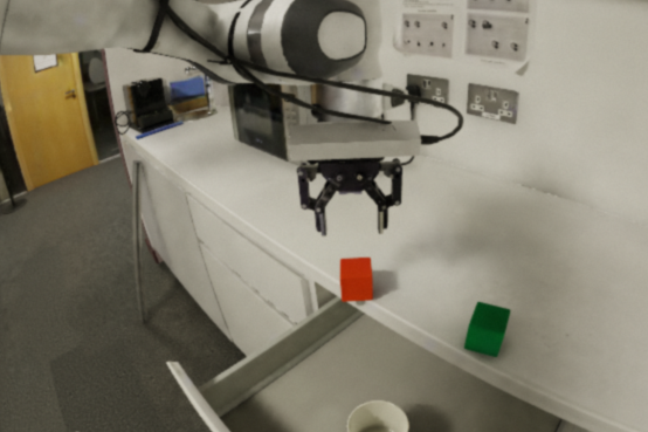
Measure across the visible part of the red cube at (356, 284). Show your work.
True span ≈ 6.7 cm
Endpoints: (356, 257), (356, 300)
Span in the image = 300 - 257 = 43 px
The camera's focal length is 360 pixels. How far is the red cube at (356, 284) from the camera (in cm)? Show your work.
Depth = focal length × true span / span in the image = 360 × 6.7 / 43 = 56.1 cm
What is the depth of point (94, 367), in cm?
125.4
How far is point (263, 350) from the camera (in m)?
0.61
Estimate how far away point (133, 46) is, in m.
0.25
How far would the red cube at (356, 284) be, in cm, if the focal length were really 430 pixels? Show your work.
Depth = focal length × true span / span in the image = 430 × 6.7 / 43 = 67.0 cm
